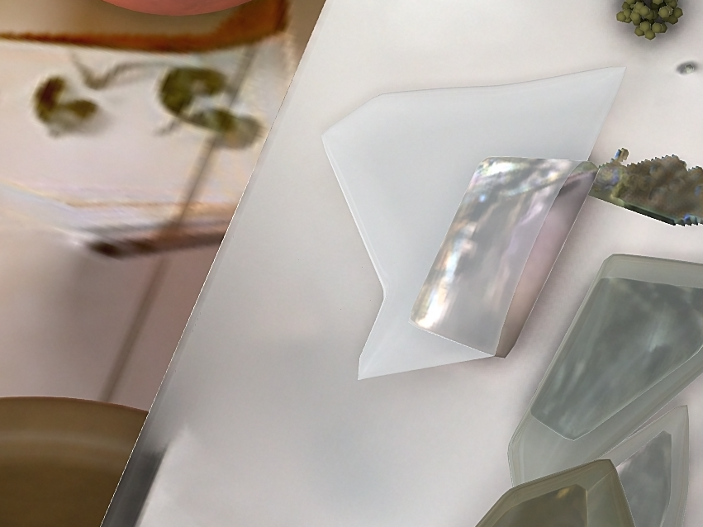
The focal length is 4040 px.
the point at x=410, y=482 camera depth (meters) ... 1.65
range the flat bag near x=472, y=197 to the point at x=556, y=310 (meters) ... 0.06
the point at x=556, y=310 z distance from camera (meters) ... 1.67
